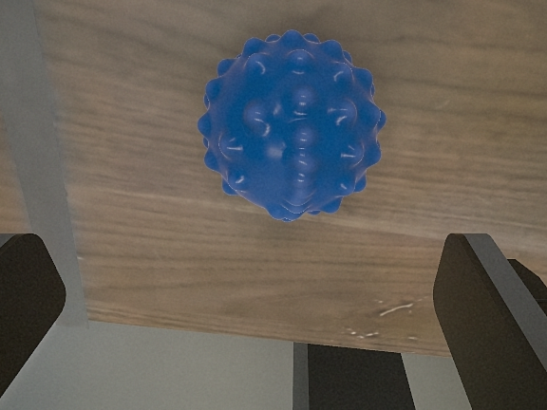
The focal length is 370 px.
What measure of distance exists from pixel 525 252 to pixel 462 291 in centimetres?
15.9

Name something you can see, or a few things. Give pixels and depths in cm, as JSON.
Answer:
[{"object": "blue spiky ball", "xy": [277, 119], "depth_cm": 9.8}]

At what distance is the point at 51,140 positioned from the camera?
0.169 meters

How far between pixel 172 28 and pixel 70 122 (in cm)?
6.2

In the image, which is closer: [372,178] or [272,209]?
[272,209]

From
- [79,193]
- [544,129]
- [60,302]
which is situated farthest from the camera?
[79,193]

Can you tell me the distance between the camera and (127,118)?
0.528ft

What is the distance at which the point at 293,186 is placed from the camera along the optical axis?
0.103 metres

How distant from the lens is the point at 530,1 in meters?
0.126

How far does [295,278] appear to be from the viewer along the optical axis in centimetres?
20.7

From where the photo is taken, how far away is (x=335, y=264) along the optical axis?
0.655 ft

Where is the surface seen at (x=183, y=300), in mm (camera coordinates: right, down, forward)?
(-52, 56, 221)

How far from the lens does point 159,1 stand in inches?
5.35

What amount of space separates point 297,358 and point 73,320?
0.443m

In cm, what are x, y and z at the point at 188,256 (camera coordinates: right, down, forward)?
(-4.5, 2.8, 20.2)

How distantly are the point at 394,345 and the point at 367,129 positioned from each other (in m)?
0.181

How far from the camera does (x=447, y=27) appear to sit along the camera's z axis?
0.436ft

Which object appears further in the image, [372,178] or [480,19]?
[372,178]
